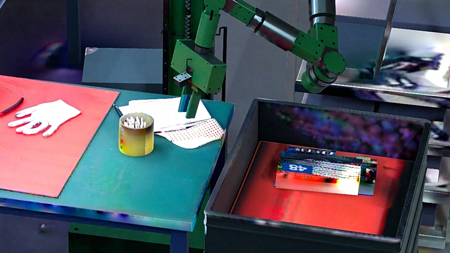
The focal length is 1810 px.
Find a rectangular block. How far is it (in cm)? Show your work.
Pixel: (327, 178)
Endpoints: (277, 166), (376, 175)
Size in the image = sqrt((376 - 277)^2 + (175 - 166)^2) = 99 px
Actual size: about 24.4 cm
Distance from the camera = focal length * actual size / size in the image = 1810 * 24.4 / 99 = 446.1 cm
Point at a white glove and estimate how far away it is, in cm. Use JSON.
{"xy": [58, 116], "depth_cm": 446.9}
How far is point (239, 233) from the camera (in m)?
4.080
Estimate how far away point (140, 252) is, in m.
4.899
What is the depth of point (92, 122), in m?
4.467
